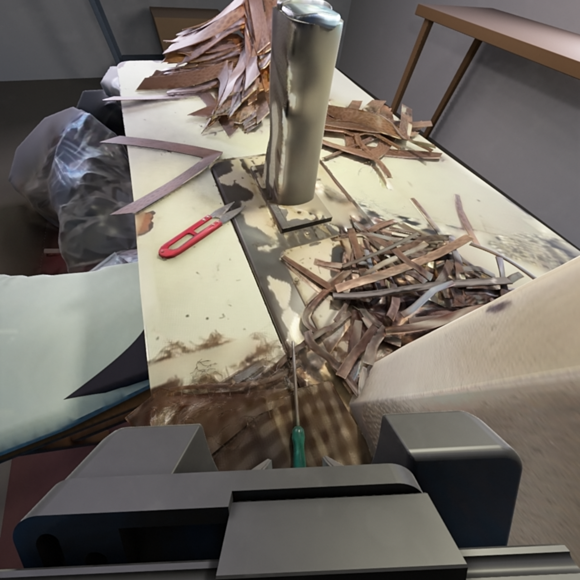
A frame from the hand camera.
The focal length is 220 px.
What's the depth to the small green screwdriver at x=300, y=456?
a) 6 inches b) 3 inches
Answer: a
What's the range from the camera to pixel x=10, y=325?
a) 9 inches b) 16 inches
Answer: b
What depth would a depth sensor at the camera report for pixel x=50, y=414?
a) 8 inches b) 15 inches
Answer: b
I'd like to know how much farther pixel x=29, y=348 is than the dark brown crumpled scrap at x=232, y=408 from where the camera is.
a) 4 inches b) 9 inches
Answer: b
Estimate the camera's range to pixel x=294, y=192.
a) 24 inches b) 12 inches c) 6 inches d) 50 inches
Answer: b
please estimate depth for pixel x=49, y=422
a) 8 inches b) 15 inches
Answer: b
